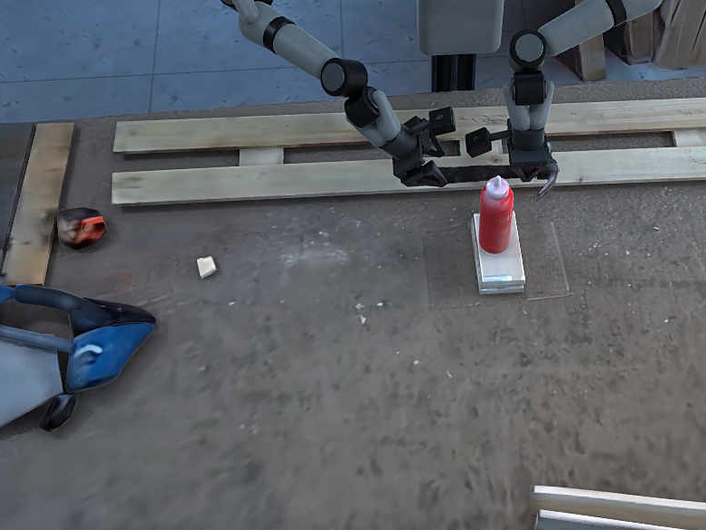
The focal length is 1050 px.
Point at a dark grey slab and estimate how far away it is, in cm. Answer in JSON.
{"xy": [9, 184], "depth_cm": 200.2}
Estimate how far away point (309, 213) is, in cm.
198.7
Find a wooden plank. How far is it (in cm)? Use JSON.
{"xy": [48, 190], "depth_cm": 200.0}
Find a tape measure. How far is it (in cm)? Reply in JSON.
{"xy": [80, 228], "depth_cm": 193.3}
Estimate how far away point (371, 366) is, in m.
1.81
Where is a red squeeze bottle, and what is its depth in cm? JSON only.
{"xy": [499, 241], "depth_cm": 184.4}
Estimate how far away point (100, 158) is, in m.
2.06
